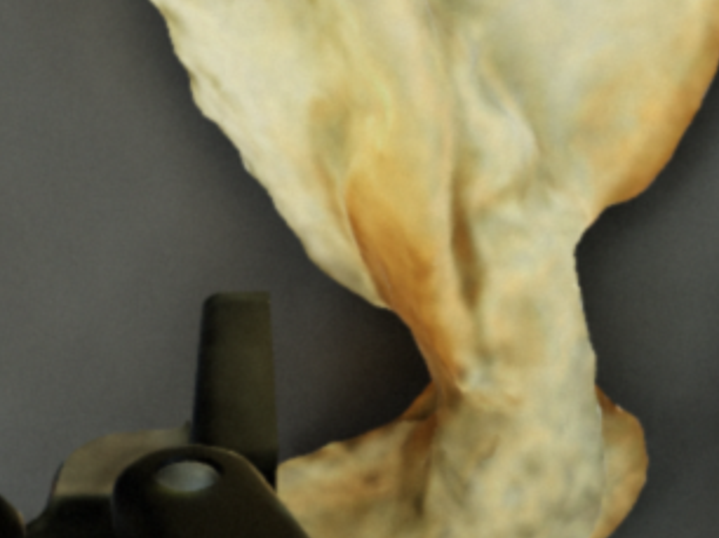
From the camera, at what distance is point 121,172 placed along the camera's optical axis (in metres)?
0.179

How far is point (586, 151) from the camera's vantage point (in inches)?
6.69

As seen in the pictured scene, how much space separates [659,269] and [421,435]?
0.036 meters

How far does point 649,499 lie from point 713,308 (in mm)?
27

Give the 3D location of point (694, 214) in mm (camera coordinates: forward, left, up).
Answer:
(186, -39, 6)

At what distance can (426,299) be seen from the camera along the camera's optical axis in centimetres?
15.9

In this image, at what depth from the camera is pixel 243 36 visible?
0.529 feet

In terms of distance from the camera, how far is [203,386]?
0.141 metres

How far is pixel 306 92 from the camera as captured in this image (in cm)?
16.2

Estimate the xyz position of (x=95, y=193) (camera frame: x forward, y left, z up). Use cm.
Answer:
(18.0, 3.1, 0.9)

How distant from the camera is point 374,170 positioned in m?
0.156

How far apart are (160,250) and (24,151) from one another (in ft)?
0.065

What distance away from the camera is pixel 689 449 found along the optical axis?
0.198m

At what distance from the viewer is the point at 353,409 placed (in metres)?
0.193

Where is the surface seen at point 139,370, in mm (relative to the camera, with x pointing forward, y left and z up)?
(189, 27, -12)

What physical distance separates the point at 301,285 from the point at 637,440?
43mm
